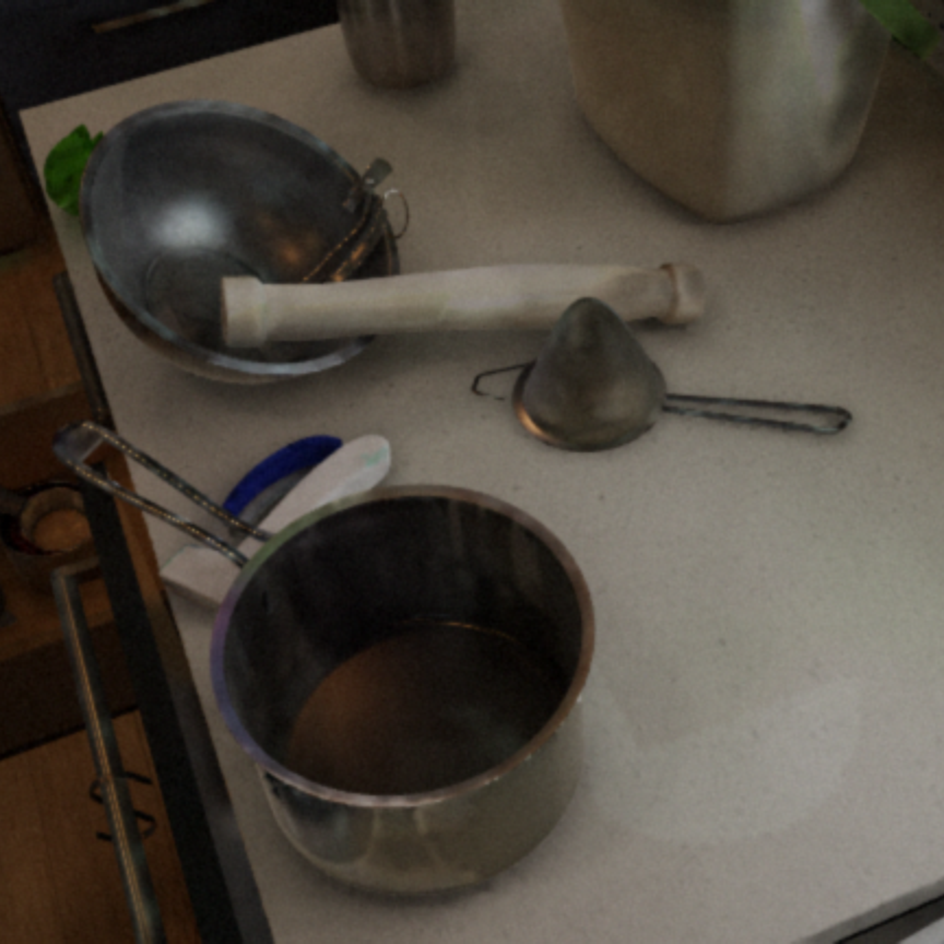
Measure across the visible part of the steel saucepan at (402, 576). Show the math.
Actual size ≈ 16.2 cm
Edges: (214, 690), (517, 507)
Apparent size = √((517 − 214)² + (690 − 507)²) = 354 px
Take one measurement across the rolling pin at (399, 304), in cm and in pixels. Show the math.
Actual size ≈ 28.9 cm
Edges: (220, 313), (705, 290)
Apparent size = √((705 − 220)² + (313 − 290)²) = 486 px
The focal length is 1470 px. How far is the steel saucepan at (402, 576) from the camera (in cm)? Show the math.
Distance from the camera = focal length × actual size / apparent size = 1470 × 16.2 / 354 = 67.3 cm
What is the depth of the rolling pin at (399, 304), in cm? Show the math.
Distance from the camera = focal length × actual size / apparent size = 1470 × 28.9 / 486 = 87.4 cm
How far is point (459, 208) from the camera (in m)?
1.02
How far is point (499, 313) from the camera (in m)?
0.87
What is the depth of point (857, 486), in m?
0.82
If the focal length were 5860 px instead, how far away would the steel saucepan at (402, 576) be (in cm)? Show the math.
Distance from the camera = focal length × actual size / apparent size = 5860 × 16.2 / 354 = 268.2 cm
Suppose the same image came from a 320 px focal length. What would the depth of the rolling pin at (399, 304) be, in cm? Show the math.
Distance from the camera = focal length × actual size / apparent size = 320 × 28.9 / 486 = 19.0 cm
